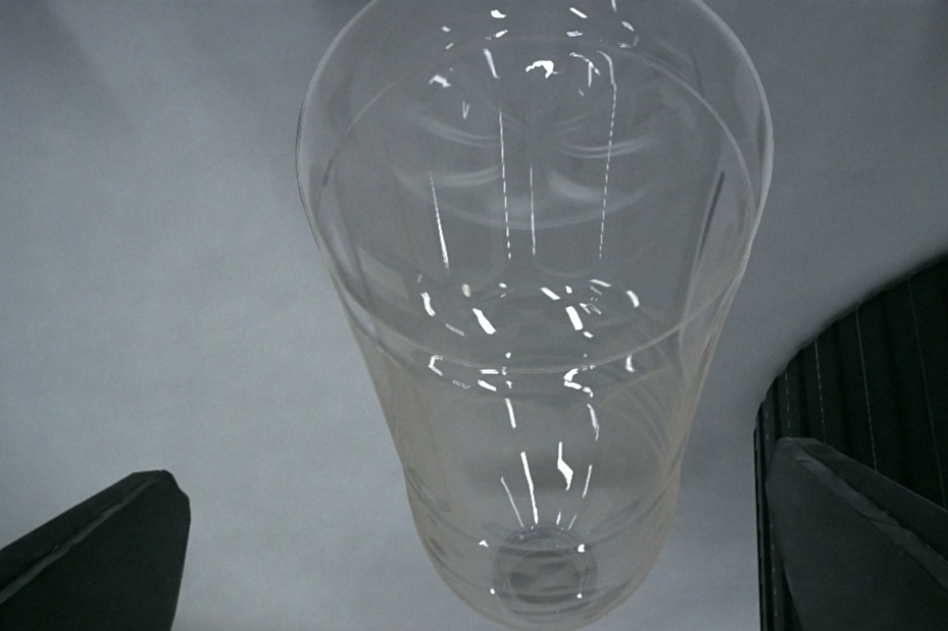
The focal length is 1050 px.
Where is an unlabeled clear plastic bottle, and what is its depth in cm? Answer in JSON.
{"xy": [537, 445], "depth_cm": 15.2}
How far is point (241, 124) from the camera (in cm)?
17.9
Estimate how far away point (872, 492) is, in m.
0.118
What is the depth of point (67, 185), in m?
0.193
